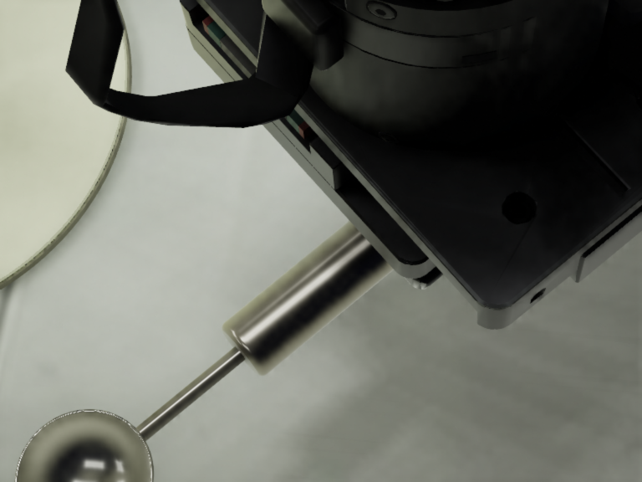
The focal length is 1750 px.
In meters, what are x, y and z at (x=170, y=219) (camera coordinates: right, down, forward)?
(-0.042, -0.006, 0.486)

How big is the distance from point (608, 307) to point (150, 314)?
124 millimetres

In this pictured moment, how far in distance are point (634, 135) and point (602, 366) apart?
167 mm

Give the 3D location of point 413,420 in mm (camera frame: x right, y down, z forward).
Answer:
(24, 47, 458)

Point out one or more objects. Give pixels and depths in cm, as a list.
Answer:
- steel kitchen utensil [309, 307]: 39.0 cm

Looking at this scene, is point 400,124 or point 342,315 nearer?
point 400,124

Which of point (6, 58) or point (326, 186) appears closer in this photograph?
point (326, 186)

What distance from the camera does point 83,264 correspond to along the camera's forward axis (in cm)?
48.3

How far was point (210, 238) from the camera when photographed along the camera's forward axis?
0.483 meters

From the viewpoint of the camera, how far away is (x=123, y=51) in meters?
0.503

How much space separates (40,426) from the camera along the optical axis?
18.36 inches

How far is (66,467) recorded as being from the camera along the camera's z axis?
1.303ft

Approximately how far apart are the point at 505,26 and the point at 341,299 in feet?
0.466

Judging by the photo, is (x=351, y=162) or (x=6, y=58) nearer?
(x=351, y=162)

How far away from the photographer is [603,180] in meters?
0.302

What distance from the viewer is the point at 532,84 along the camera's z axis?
0.938 ft

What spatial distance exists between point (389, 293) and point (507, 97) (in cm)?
19.0

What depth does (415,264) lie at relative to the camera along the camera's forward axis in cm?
31.8
